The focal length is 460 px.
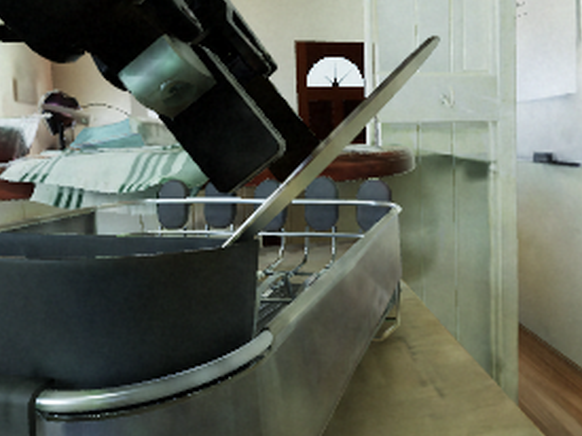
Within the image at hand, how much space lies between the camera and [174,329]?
15.3 centimetres

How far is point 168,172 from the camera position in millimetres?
648

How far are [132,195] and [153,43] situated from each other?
21.80 inches

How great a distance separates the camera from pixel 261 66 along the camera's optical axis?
177mm

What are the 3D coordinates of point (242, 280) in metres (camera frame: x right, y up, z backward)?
(-0.017, -0.019, -0.168)

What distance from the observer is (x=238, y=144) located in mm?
129

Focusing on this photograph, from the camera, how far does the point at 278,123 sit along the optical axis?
0.577 feet

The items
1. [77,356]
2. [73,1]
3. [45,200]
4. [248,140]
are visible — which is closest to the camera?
[73,1]

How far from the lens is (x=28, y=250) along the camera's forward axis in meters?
0.22

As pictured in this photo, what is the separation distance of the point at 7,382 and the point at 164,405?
0.04m

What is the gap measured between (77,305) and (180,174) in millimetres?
502

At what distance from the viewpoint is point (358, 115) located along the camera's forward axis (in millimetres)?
151

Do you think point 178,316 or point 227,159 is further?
point 178,316

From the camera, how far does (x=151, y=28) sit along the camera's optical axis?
4.60 inches

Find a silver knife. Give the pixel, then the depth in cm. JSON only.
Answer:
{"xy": [403, 70], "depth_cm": 14.6}

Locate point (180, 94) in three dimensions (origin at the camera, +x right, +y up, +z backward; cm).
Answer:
(-3.0, 3.4, -12.8)

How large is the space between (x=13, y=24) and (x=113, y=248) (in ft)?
0.35

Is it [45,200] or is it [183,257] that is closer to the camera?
[183,257]
